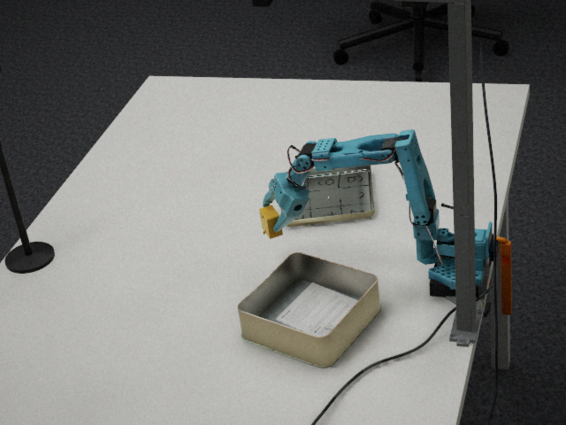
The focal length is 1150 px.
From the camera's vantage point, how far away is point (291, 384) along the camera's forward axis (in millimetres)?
1721

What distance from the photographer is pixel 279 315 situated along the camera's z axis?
185.6 centimetres

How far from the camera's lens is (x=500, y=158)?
7.195 ft

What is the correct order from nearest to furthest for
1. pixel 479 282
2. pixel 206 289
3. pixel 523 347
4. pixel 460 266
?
pixel 460 266, pixel 479 282, pixel 206 289, pixel 523 347

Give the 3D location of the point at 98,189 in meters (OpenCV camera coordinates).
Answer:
(-0.365, -0.046, 2.271)

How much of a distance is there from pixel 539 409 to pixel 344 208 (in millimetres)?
869

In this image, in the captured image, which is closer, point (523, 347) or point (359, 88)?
point (359, 88)

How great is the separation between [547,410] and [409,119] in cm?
79.4

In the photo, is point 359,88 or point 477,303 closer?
point 477,303

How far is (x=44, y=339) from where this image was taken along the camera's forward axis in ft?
6.180

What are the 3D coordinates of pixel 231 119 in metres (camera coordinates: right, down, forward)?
(-0.110, -0.197, 2.449)

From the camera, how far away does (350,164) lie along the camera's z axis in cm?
178.5

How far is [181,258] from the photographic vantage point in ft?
6.677

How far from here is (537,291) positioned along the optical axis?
302.6cm

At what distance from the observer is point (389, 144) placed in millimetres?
1768

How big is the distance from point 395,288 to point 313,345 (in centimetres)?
22.8

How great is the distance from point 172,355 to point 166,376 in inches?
1.97
